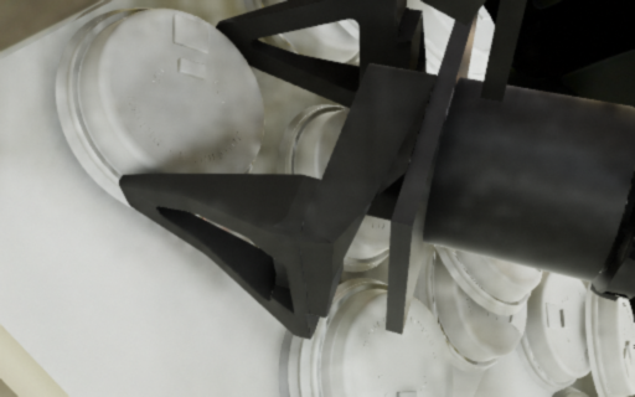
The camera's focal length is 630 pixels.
<question>Which one is farther, camera-wise: the point at 177,201 or the point at 342,4?</question>
<answer>the point at 342,4</answer>
<question>Estimate the distance from the camera to the point at 206,169. (Unit: cm)</question>
<answer>22.9 centimetres</answer>
<question>Please report the distance between the lens and the point at 247,285. (Unit: cm)</question>
<answer>21.3 centimetres</answer>
<question>The point at 381,294 is how far from the camera, in cm?</question>
<answer>26.9 centimetres</answer>
<question>depth of the white lid located at 106,82
(Unit: cm)</question>
<answer>20.9 centimetres</answer>
<question>Depth to the point at 395,309, please. (Unit: cm)</question>
<answer>20.0 centimetres</answer>
<question>I want to know how far the point at 206,169 is from the white lid located at 106,82. (Unit: cm)</question>
<answer>4.5 centimetres</answer>
